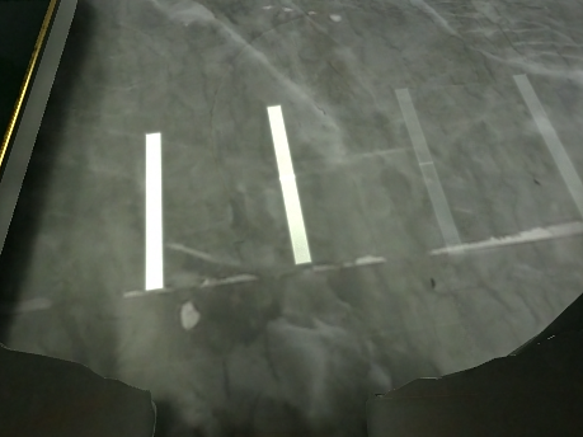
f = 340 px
Pixel (73, 84) lies roughly 12.6 cm from the fingertips.
In the plane normal to the approach direction, the tool must move to align with pixel (428, 249) by 5.2 cm right and 3.0 cm up.
The side-to-side move that centers the gripper on pixel (170, 234) is 2.9 cm left.
In gripper coordinates, the vertical delta from the gripper's pointing axis to pixel (170, 234) is 3.4 cm up.
